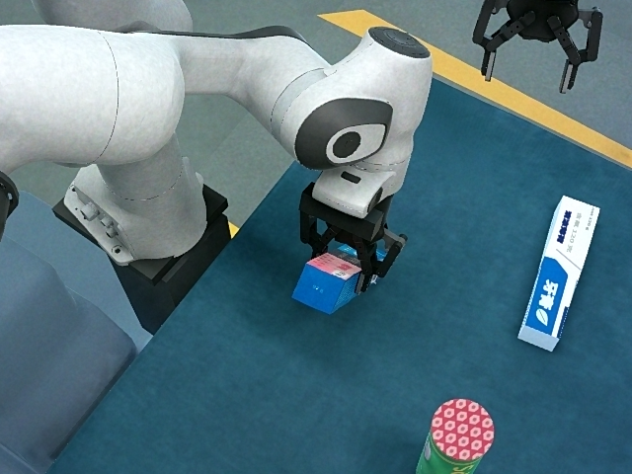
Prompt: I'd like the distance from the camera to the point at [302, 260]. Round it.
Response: about 124 cm

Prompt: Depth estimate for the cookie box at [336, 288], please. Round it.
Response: about 99 cm

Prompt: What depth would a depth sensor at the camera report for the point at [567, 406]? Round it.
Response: about 113 cm

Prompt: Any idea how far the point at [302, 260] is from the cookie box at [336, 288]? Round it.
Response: about 25 cm

